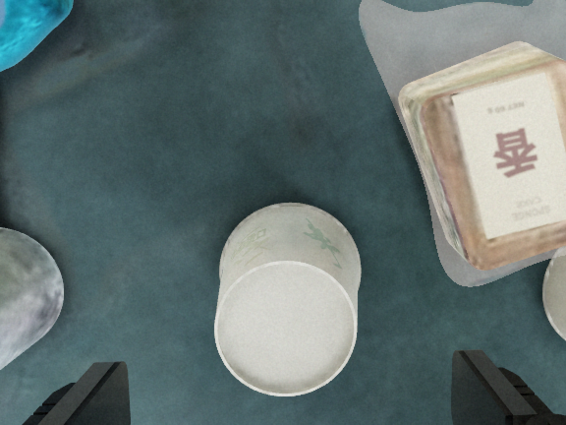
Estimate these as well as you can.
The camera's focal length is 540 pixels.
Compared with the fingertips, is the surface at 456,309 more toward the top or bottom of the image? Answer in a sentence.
The surface at 456,309 is nearer the top of the image than the fingertips.
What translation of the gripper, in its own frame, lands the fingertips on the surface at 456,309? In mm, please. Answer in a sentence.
The gripper should go 85 mm to the right, 25 mm down and 131 mm forward.
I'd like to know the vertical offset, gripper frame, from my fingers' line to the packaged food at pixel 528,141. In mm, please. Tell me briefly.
Just 64 mm up.
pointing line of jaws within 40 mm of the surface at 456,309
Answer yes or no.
No
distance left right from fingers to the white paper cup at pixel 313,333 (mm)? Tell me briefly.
7 mm to the right, roughly.
